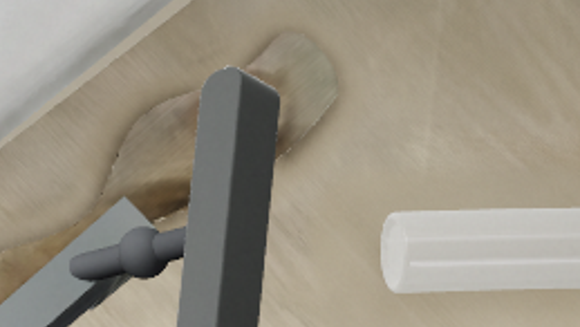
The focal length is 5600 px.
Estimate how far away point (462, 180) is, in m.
3.543
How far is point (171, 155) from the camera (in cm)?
349.5
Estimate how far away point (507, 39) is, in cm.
359.1
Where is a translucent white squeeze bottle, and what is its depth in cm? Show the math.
Position in the image: (406, 251)
Edges: (506, 208), (508, 288)
Span in the image = √((508 − 506)² + (288 − 208)²) = 80 px
Physical span ≈ 5.0 cm
Depth = focal length × physical span / span in the image = 5600 × 5.0 / 80 = 350.0 cm
